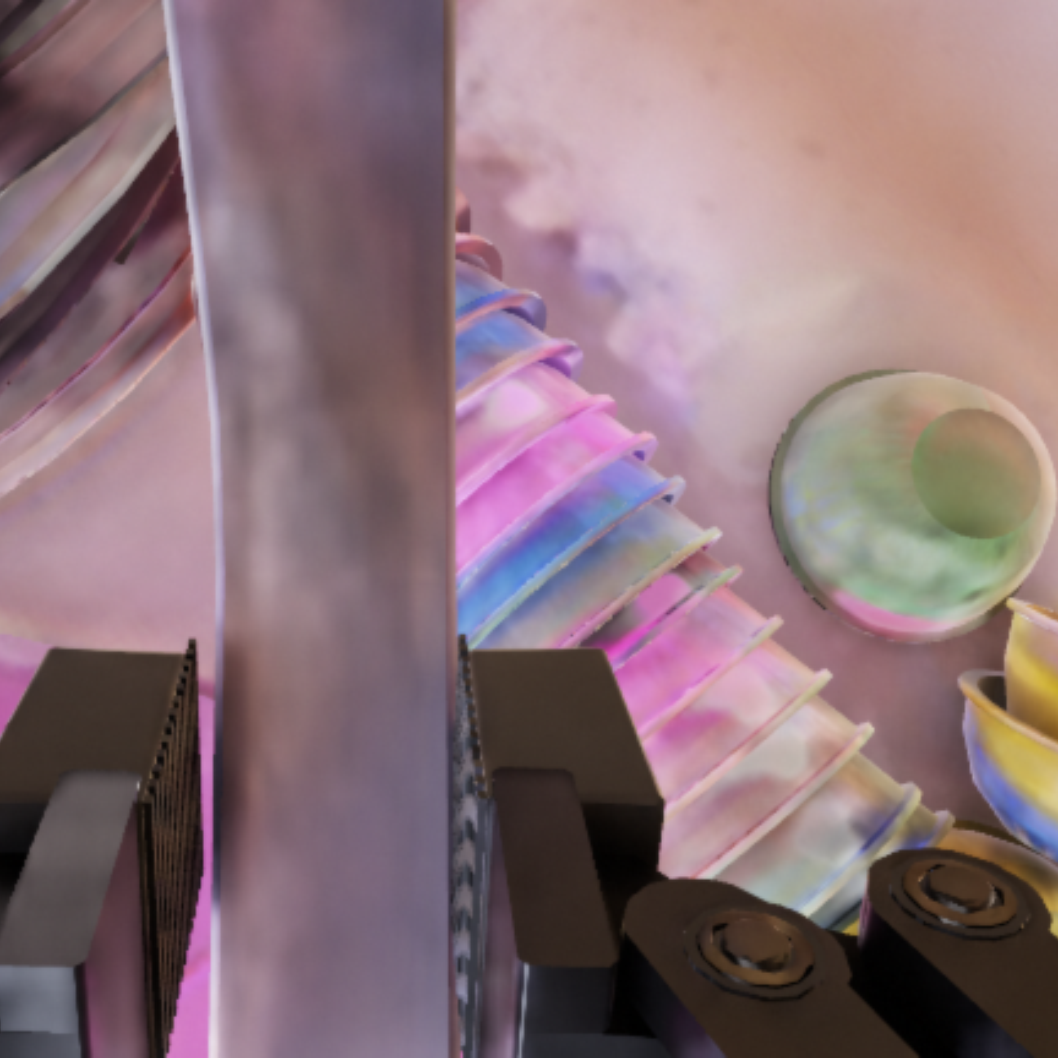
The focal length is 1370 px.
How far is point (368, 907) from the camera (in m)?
0.08
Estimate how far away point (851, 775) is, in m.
0.23
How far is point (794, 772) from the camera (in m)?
0.23
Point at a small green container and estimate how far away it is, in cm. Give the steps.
Location: (865, 486)
Edge pixels: (771, 460), (1042, 550)
Apparent span = sqrt((1042 - 771)^2 + (550 - 460)^2) = 286 px
True span ≈ 5.6 cm
Distance = focal length * true span / apparent span = 1370 * 5.6 / 286 = 26.8 cm
